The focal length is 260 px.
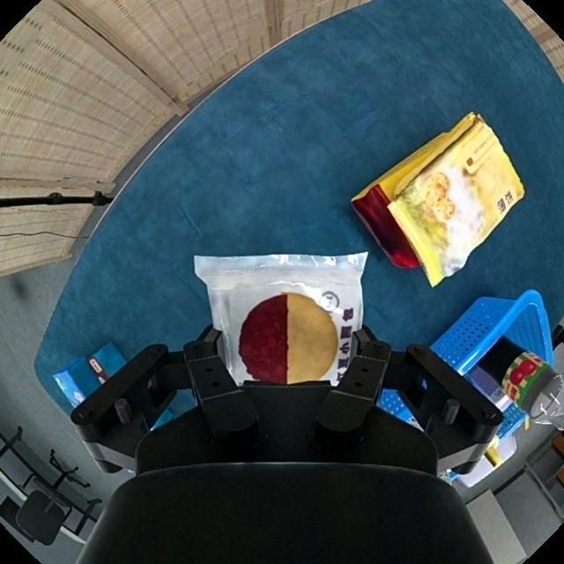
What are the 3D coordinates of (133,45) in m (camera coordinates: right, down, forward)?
(-0.395, -0.629, 0.383)

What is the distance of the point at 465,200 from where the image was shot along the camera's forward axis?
0.168 metres

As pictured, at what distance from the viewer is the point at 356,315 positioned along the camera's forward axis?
0.124 meters

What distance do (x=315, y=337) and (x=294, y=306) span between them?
0.064 feet

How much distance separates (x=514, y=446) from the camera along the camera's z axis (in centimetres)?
38.1

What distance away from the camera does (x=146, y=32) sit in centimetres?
36.5

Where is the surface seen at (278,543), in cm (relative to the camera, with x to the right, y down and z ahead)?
(0.0, 2.4, 1.5)

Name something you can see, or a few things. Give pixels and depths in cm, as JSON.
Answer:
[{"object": "yellow snack bag", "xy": [463, 189], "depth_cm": 16.6}]

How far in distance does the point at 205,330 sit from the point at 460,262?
0.680 ft

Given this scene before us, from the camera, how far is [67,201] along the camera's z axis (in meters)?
0.500

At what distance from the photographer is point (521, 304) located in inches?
7.80

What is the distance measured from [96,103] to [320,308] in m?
0.865

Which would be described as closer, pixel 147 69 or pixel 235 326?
pixel 235 326

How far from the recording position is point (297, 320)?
12.2 centimetres

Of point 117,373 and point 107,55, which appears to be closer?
point 117,373

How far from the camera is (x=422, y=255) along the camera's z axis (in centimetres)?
20.1

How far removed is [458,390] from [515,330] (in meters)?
0.363

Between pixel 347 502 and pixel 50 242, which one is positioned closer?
pixel 347 502
